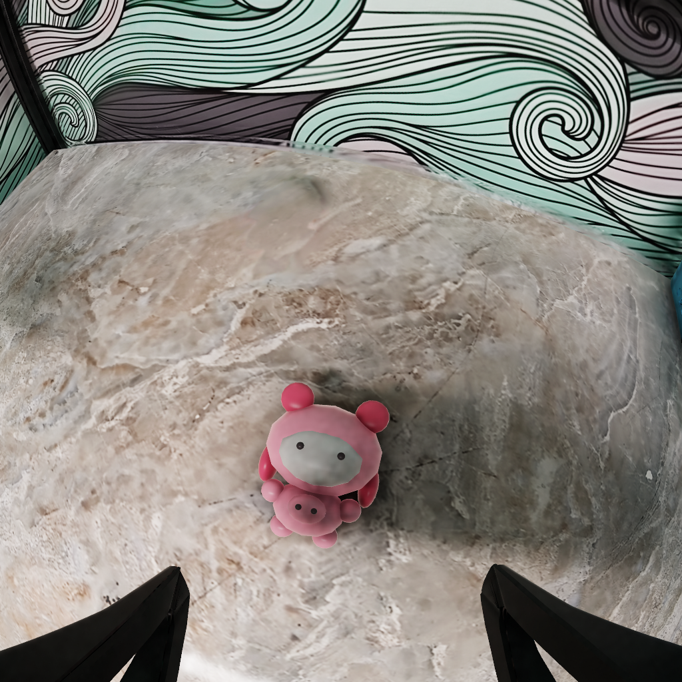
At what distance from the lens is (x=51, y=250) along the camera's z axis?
0.833 ft

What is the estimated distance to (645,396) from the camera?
19.9 centimetres

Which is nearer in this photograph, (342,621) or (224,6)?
(342,621)

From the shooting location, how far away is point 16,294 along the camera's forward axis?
229 millimetres

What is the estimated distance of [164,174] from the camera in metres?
0.300

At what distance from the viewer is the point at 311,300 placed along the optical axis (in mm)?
229

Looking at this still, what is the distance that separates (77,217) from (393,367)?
0.348 m

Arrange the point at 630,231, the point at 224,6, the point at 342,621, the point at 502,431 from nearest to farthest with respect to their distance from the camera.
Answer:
the point at 342,621 → the point at 502,431 → the point at 224,6 → the point at 630,231

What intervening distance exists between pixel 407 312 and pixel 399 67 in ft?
0.760

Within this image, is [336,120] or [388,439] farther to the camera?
[336,120]

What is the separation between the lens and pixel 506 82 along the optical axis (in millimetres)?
222

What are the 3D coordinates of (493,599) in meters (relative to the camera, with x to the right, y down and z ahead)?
(0.045, 0.076, 0.074)

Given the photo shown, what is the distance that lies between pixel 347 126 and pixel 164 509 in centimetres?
36.8

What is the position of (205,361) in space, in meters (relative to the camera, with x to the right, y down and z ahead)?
(-0.085, 0.013, 0.206)

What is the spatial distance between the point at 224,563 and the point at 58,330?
21.6 centimetres

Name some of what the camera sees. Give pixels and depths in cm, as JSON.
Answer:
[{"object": "small pink figurine", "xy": [301, 449], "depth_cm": 14.2}]

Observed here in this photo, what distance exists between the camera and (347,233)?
258 mm

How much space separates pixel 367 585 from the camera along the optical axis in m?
0.150
